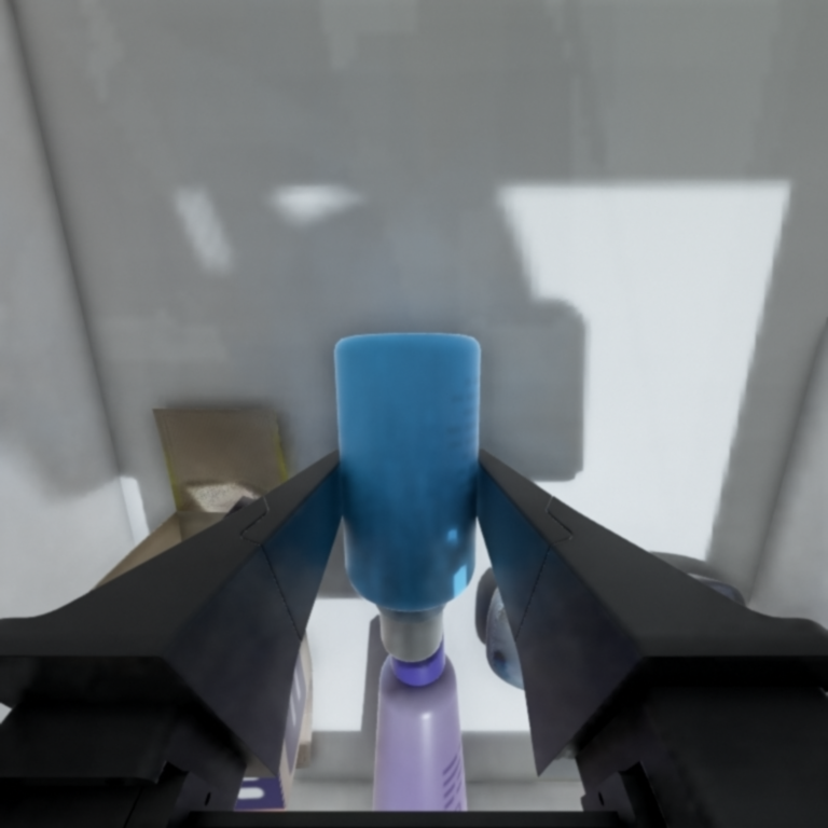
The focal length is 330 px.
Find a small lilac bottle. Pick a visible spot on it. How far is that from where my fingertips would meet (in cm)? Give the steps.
Where the fingertips would meet: at (415, 457), depth ≈ 11.2 cm
Small lilac bottle: at (406, 769), depth ≈ 12.5 cm
Forward = object depth - fingertip depth = 12.5 - 11.2 = 1.3 cm
Right of the fingertips ≈ -0.3 cm
Down from the fingertips ≈ 12.2 cm
Total distance = √(forward² + right² + down²) = √(1.3² + (-0.3)² + 12.2²) = 12.3 cm
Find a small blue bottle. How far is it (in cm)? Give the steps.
Pixel: (415, 468)
Edges: (407, 333), (407, 611)
Size in the image = 611 - 333 = 278 px
Physical size ≈ 7.3 cm
Distance from the camera = focal length × physical size / size in the image = 330 × 7.3 / 278 = 8.7 cm
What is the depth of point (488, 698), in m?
0.163
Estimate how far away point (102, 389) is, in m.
0.129
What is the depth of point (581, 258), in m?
0.116
